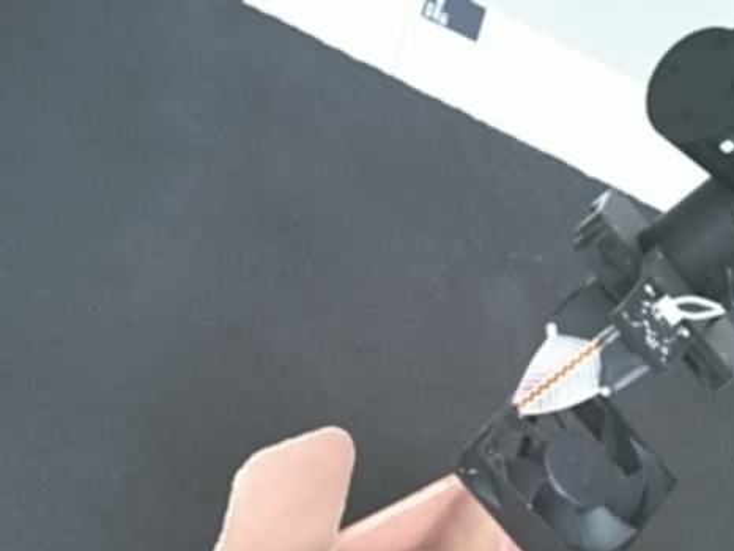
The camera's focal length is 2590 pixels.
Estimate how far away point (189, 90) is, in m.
1.631
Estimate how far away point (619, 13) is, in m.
3.052
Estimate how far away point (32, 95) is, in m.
1.571
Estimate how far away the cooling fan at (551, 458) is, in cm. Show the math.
Actual size ≈ 9.6 cm
Endpoints: (503, 404), (630, 549)
Apparent size = √((630 - 503)² + (549 - 404)²) = 193 px
Distance from the camera = focal length · actual size / apparent size = 2590 · 9.6 / 193 = 128.8 cm
